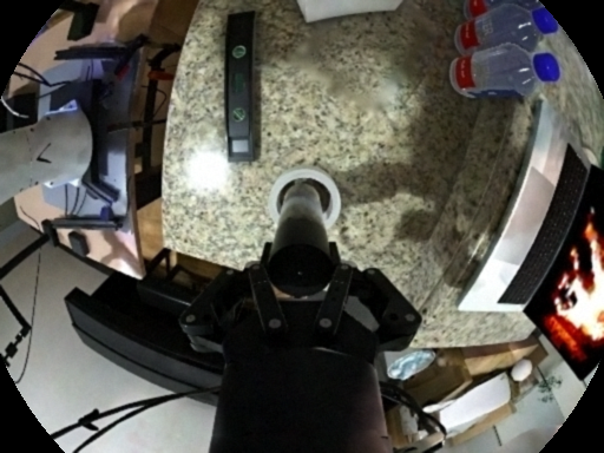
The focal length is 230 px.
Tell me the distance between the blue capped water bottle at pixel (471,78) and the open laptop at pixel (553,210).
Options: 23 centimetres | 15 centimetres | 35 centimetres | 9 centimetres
23 centimetres
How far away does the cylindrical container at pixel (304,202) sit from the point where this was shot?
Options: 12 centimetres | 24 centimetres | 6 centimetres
24 centimetres
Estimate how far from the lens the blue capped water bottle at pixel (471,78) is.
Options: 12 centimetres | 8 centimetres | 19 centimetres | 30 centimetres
19 centimetres
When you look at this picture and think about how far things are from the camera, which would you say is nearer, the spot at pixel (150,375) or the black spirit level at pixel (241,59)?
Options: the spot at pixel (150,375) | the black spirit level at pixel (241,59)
the black spirit level at pixel (241,59)
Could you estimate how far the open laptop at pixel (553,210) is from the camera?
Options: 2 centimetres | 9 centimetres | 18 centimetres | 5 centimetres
18 centimetres
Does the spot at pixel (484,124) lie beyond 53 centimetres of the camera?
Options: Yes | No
No
